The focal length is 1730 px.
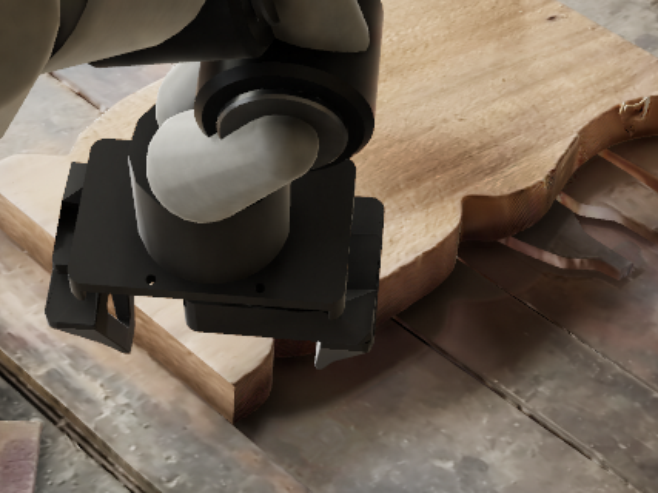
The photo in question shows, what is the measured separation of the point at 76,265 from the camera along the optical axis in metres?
0.635

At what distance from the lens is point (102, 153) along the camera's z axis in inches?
26.05

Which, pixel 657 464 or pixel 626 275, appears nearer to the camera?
pixel 657 464

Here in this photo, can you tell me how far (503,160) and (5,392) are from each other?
268 mm

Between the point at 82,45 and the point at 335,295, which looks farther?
the point at 335,295

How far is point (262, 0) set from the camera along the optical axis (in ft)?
1.653

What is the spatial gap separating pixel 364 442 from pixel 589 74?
0.269 meters

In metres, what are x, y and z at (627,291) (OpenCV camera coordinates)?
(0.144, 0.022, 0.831)

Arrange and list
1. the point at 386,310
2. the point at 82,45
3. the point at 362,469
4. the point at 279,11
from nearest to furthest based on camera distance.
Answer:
1. the point at 82,45
2. the point at 279,11
3. the point at 362,469
4. the point at 386,310

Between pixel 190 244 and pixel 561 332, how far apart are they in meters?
0.254

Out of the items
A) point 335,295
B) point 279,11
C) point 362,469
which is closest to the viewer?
point 279,11

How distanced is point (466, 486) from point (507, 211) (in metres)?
0.162

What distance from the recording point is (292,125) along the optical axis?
536 millimetres

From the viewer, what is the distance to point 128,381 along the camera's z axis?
750 mm

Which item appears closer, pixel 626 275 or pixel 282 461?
pixel 282 461

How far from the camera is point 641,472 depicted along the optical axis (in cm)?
73.9

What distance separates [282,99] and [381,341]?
0.917 feet

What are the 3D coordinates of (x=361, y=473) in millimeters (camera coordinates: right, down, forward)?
(14, 96, 729)

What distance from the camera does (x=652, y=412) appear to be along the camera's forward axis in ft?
2.520

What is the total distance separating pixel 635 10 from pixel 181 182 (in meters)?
0.512

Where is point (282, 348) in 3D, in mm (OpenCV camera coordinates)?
(-21, 46, 775)

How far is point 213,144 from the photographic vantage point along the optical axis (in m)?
0.556

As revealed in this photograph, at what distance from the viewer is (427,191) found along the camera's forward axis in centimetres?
82.7
